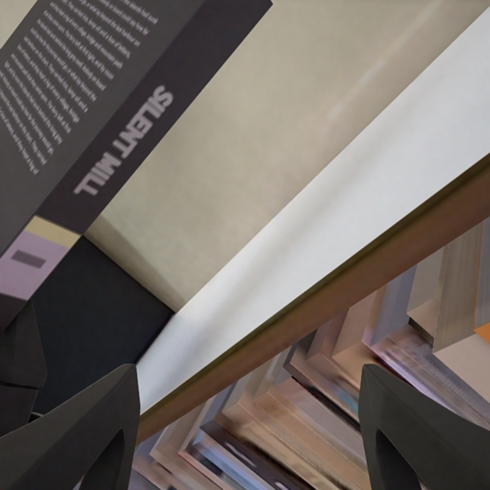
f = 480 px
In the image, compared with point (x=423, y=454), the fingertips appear higher.
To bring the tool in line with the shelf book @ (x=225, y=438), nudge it left.
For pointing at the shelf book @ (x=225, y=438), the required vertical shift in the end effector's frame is down.
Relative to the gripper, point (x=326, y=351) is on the right.
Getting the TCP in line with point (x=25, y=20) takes 0.127 m left and 0.086 m up.
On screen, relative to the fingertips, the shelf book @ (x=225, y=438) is lower.
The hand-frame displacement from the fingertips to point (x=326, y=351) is 0.057 m right, 0.127 m down and 0.196 m forward.
